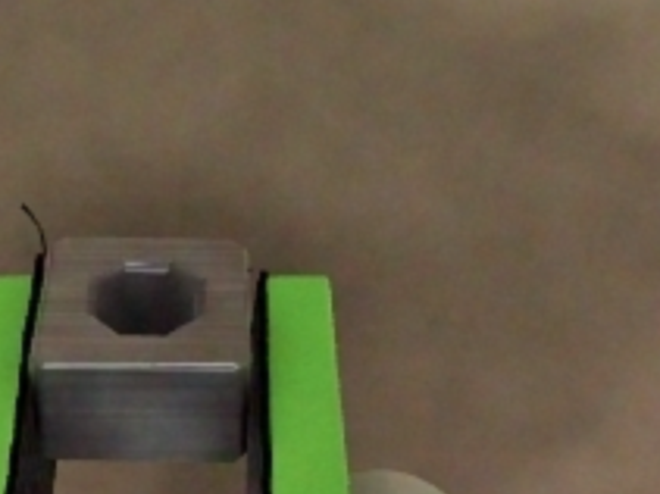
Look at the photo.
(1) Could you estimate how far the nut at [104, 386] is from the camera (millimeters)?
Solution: Its depth is about 117 mm.
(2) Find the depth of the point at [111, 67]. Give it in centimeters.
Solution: That's 14.7 cm.
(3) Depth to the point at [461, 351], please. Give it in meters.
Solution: About 0.180 m from the camera.
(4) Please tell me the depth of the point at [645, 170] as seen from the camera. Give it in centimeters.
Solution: About 16.3 cm.
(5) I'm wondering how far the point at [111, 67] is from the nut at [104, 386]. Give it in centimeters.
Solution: Just about 4.7 cm.
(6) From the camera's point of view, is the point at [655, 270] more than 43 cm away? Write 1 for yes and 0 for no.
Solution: 0
